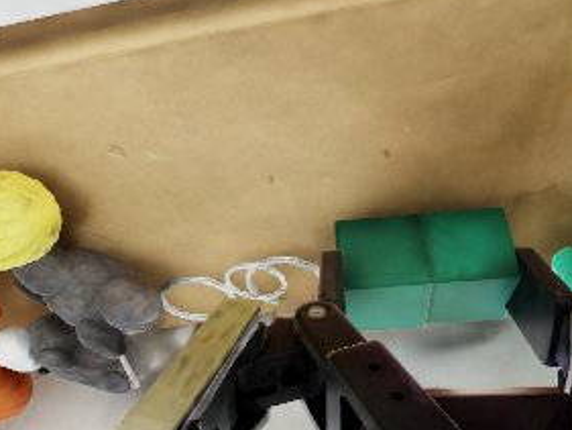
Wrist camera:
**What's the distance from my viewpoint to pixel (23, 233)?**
5.6 in

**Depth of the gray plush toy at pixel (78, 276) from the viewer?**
6.7 in

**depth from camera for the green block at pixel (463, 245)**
6.1 in

